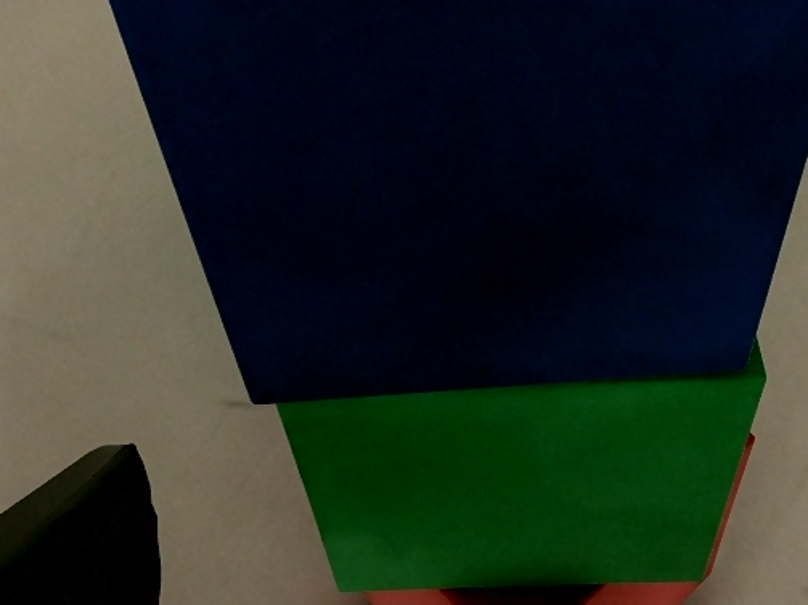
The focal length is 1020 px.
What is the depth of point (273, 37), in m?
0.068
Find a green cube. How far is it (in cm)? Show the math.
Pixel: (571, 522)
Opposite edges: (313, 516), (742, 457)
Apparent span = sqrt((742 - 313)^2 + (516 - 457)^2) = 433 px
Physical span ≈ 5.0 cm
Distance = focal length * physical span / apparent span = 1020 * 5.0 / 433 = 11.8 cm
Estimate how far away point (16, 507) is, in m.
0.098
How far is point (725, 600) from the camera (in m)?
0.187
